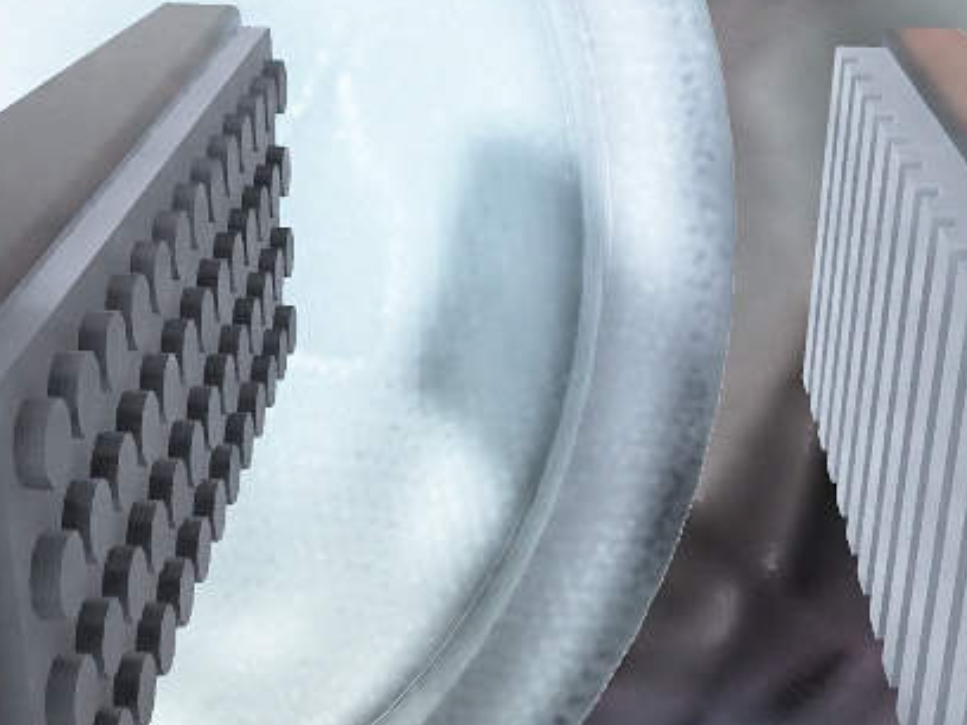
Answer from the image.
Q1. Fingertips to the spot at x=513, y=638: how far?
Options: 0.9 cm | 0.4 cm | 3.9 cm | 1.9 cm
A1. 3.9 cm

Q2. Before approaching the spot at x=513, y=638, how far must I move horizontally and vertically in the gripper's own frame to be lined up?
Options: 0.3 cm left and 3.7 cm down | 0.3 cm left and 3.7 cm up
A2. 0.3 cm left and 3.7 cm down

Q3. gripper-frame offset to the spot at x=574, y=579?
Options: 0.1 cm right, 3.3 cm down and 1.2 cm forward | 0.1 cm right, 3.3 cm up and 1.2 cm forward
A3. 0.1 cm right, 3.3 cm down and 1.2 cm forward

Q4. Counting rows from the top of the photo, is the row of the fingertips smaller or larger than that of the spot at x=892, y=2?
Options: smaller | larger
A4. larger

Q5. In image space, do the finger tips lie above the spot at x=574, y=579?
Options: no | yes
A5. yes

